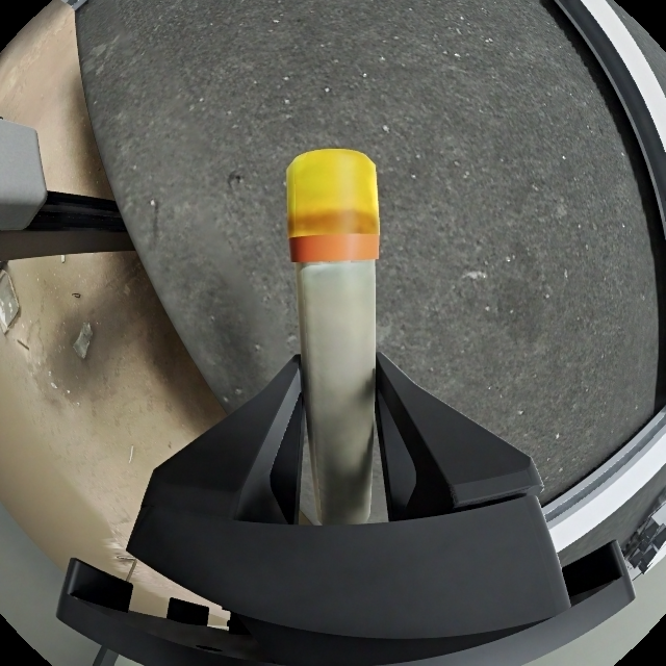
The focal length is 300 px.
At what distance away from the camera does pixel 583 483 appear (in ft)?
0.798

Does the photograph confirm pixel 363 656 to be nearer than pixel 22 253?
Yes

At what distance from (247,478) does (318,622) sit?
0.088ft

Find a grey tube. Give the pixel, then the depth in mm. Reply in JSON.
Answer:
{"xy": [336, 406], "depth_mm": 94}

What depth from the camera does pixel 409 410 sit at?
0.067 metres

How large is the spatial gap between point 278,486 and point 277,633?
0.214 ft

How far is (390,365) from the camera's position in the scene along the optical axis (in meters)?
0.097

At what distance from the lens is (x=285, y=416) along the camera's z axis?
7.8cm

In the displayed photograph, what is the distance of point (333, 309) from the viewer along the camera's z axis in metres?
0.086

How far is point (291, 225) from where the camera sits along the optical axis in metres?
0.084

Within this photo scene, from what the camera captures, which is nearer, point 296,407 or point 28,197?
point 296,407

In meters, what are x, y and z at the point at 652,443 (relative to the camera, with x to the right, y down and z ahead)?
(0.405, 0.140, 0.203)

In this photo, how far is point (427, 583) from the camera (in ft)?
0.098

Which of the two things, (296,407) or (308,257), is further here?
(296,407)

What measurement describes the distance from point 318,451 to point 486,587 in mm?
81

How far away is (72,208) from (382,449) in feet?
2.355

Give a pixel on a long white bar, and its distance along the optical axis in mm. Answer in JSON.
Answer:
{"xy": [608, 485], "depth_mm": 214}

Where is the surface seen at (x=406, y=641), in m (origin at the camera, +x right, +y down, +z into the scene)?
(0.009, 0.040, 0.023)

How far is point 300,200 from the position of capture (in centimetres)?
7.9
